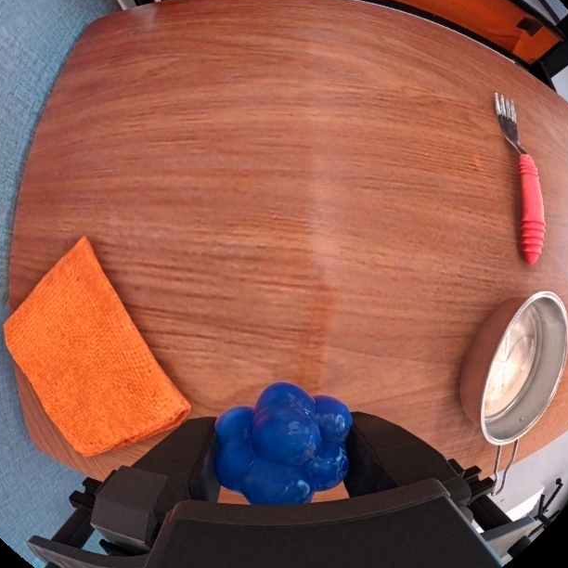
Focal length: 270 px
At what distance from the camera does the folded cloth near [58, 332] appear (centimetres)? 11.5cm.
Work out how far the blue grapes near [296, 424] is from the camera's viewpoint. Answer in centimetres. 6.2cm.
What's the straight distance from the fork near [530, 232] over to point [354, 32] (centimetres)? 18.2cm.
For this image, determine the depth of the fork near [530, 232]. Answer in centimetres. 12.3cm.
